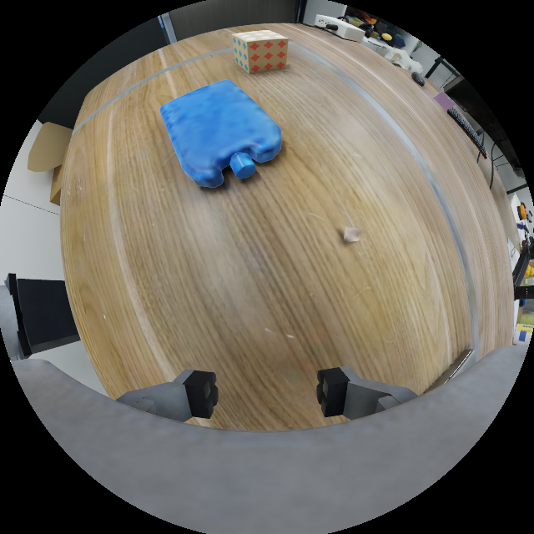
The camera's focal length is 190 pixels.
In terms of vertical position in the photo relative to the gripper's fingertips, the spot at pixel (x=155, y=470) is further down.
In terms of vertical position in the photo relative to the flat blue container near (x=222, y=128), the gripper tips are further down.
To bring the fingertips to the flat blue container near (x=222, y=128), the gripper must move 39mm left, 178mm up and 36mm forward.
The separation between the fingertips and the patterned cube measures 336mm.
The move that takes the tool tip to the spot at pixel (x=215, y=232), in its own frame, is 41mm left, 88mm up and 57mm forward.
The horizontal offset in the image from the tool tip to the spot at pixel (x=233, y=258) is 26mm left.
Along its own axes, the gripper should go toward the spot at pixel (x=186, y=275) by 64mm left and 54mm up.
